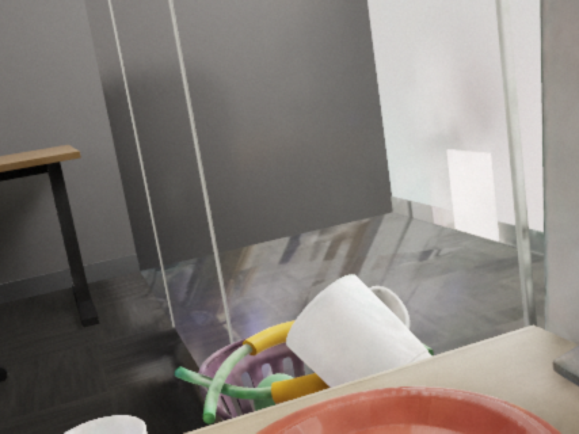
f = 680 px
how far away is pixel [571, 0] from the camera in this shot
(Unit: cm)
Around 33.2 cm
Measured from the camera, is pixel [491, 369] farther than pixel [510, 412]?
Yes
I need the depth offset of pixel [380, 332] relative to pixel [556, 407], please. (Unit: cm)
Around 16.9 cm
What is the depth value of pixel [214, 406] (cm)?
Around 49.5 cm
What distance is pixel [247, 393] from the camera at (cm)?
Around 52.1 cm
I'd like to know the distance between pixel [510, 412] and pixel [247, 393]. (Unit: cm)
Around 28.2 cm
